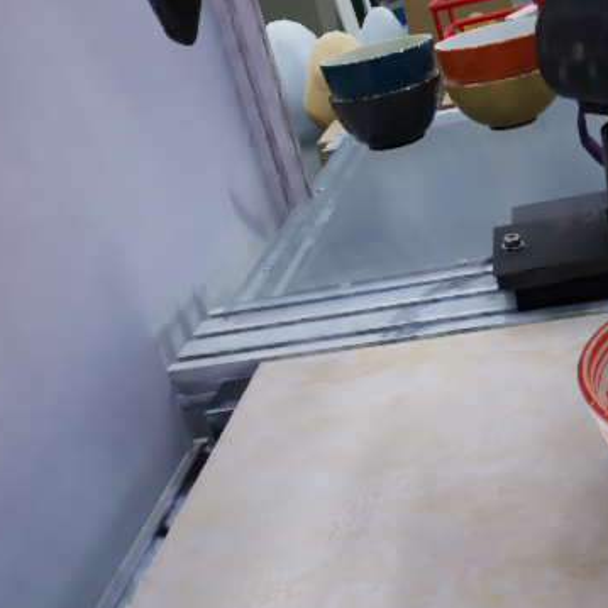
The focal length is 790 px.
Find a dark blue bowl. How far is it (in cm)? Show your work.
Pixel: (400, 70)
Edges: (325, 82), (433, 55)
Size in the image = sqrt((433 - 325)**2 + (82 - 55)**2) = 111 px
True size ~ 11.3 cm
Distance from the camera = focal length * true size / size in the image = 790 * 11.3 / 111 = 80.4 cm
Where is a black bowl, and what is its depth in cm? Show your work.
Pixel: (380, 116)
Edges: (342, 126), (438, 103)
Size in the image = sqrt((438 - 342)**2 + (126 - 103)**2) = 99 px
True size ~ 10.2 cm
Distance from the camera = focal length * true size / size in the image = 790 * 10.2 / 99 = 81.4 cm
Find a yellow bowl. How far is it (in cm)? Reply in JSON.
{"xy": [481, 105], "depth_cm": 76.1}
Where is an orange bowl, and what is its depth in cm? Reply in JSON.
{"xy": [471, 49], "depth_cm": 72.7}
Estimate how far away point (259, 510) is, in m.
0.353
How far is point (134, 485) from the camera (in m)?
0.448
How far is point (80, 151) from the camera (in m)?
0.438
